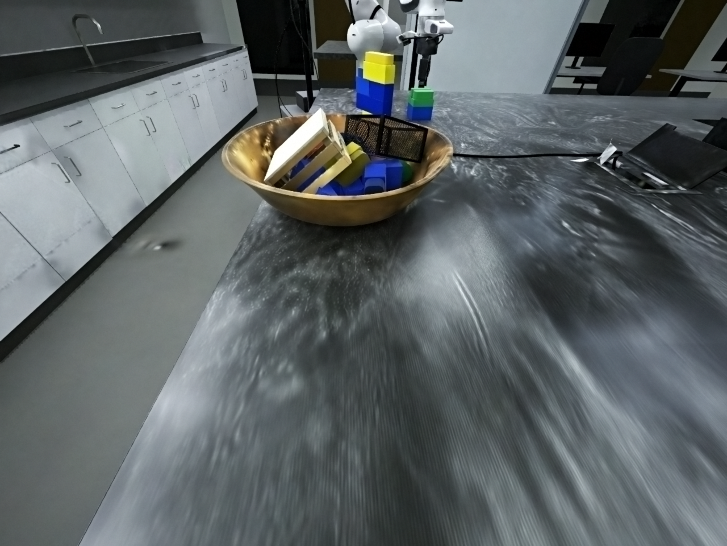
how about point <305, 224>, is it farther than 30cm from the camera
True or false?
true
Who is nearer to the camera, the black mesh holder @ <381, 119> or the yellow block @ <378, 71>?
black mesh holder
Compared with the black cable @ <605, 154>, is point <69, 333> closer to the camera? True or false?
false
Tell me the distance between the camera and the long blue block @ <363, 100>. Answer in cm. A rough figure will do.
80
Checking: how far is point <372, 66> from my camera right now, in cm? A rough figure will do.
73
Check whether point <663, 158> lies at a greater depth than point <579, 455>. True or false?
true
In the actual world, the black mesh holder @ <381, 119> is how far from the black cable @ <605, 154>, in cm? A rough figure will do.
51
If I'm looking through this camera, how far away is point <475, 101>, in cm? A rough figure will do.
111
